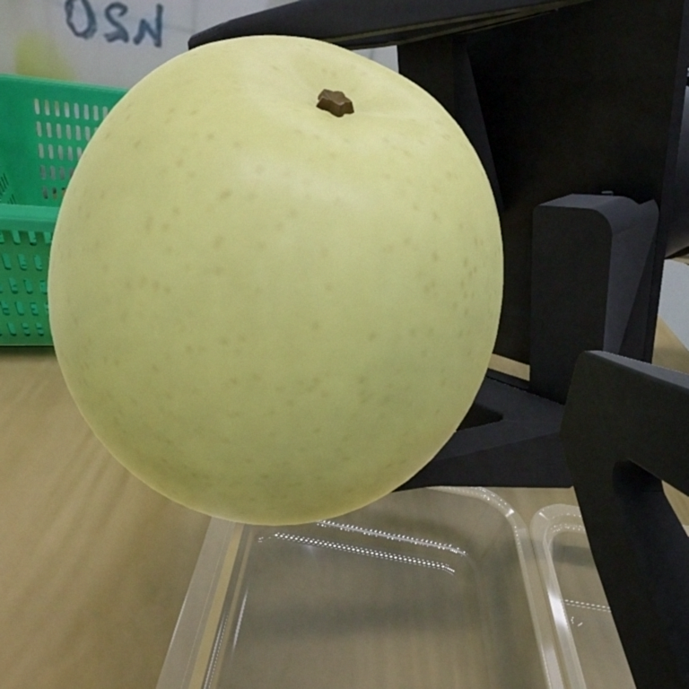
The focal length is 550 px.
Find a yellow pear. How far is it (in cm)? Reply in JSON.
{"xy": [240, 310], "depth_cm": 6.0}
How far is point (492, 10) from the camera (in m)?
0.09
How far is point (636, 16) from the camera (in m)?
0.12
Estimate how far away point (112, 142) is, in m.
0.07
